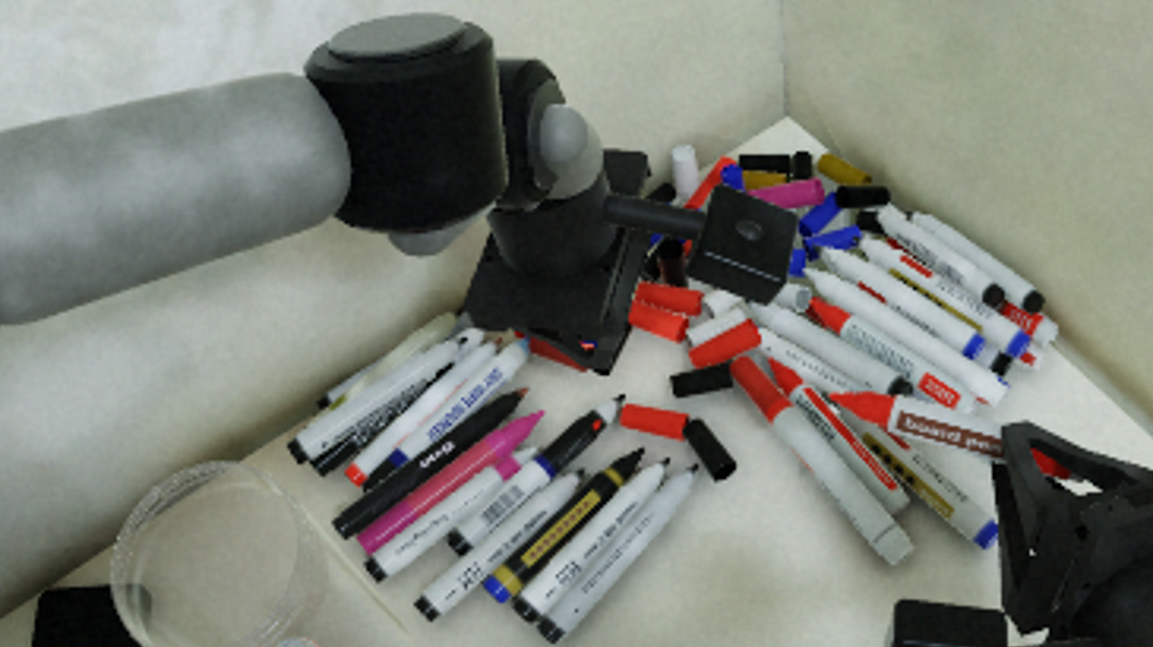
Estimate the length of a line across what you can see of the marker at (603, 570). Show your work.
Actual size ≈ 13.2 cm
Opposite edges: (544, 637), (697, 466)
Apparent size = √((697 - 544)² + (637 - 466)²) = 229 px
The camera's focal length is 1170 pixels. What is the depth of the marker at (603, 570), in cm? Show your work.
Distance = focal length × actual size / apparent size = 1170 × 13.2 / 229 = 67.4 cm
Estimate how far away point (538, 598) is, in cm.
62.1
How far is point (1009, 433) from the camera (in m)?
0.491
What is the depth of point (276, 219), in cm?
34.9
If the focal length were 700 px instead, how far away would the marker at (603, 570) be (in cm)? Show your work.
Distance = focal length × actual size / apparent size = 700 × 13.2 / 229 = 40.3 cm
